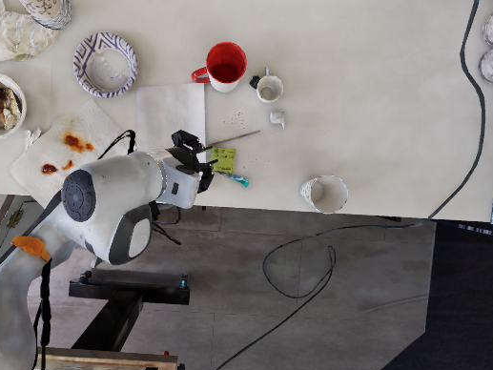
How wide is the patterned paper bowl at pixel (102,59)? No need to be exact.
15 cm
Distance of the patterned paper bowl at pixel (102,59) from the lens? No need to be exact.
76 cm
